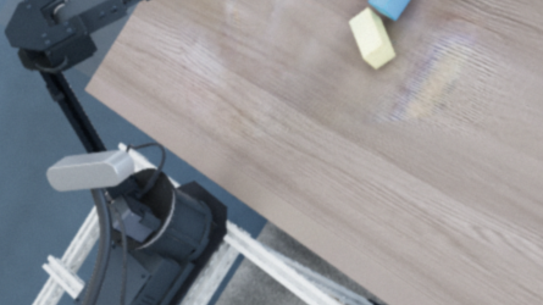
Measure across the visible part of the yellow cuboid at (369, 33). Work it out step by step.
Real span: about 6.7 cm
Opposite edges: (361, 12), (382, 64)
Span in the image = sqrt((382 - 361)^2 + (64 - 12)^2) = 56 px
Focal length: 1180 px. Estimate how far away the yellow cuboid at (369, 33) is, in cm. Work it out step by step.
Distance = focal length * real span / span in the image = 1180 * 6.7 / 56 = 141.2 cm
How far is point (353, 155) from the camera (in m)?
1.32
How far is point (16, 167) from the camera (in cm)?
191.3
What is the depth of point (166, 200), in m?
1.37
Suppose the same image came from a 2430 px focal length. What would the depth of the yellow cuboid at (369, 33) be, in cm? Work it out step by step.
Distance = focal length * real span / span in the image = 2430 * 6.7 / 56 = 290.7 cm
